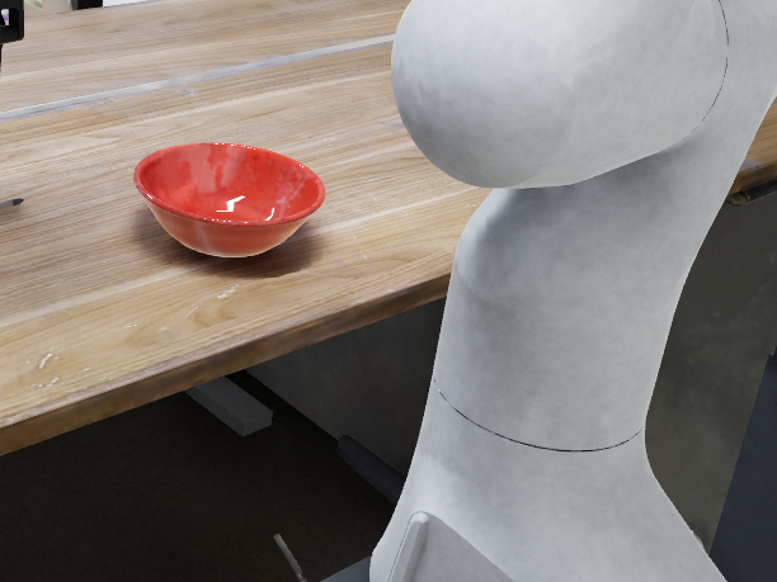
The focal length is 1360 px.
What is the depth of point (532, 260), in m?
0.650
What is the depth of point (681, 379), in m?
1.822
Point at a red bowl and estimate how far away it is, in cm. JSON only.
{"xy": [232, 180], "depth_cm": 122.8}
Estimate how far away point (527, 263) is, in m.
0.650
